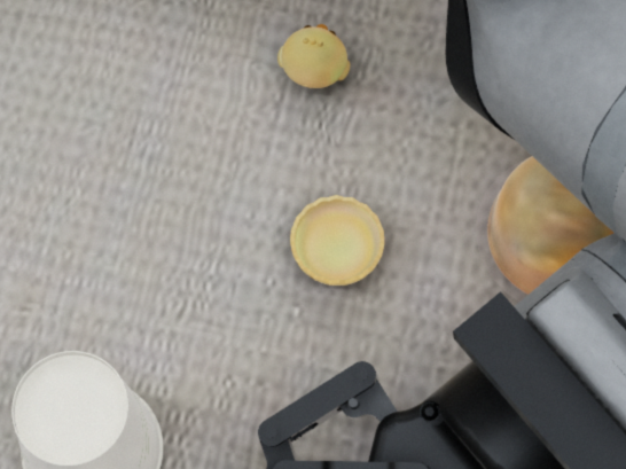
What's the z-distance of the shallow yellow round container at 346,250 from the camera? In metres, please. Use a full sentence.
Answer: From the viewpoint of this photo, the shallow yellow round container at 346,250 is 0.867 metres away.
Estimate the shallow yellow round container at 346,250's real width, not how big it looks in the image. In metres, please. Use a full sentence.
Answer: The physical width of the shallow yellow round container at 346,250 comes out to 0.047 metres.
